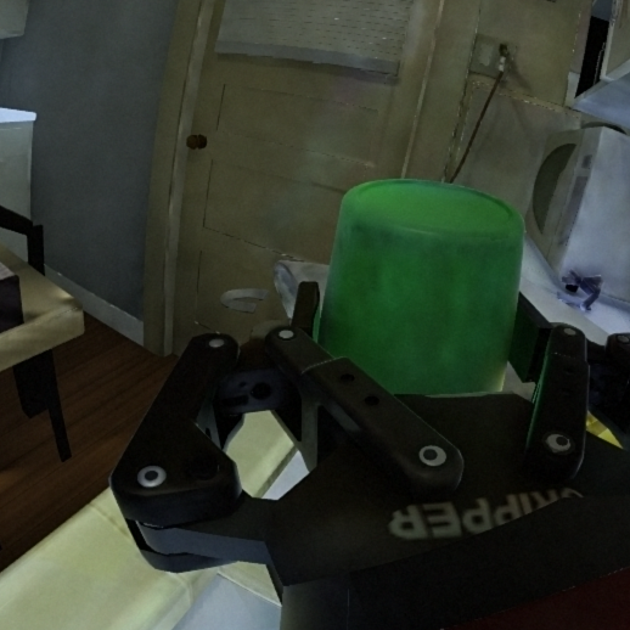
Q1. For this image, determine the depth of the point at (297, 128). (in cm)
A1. about 123.4 cm

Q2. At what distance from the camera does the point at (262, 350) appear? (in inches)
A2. about 4.7 in

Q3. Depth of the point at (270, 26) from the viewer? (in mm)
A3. about 1105 mm

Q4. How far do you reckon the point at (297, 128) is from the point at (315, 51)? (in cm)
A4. about 25.0 cm

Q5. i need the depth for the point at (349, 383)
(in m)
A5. about 0.089 m

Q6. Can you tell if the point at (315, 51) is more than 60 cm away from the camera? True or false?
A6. true

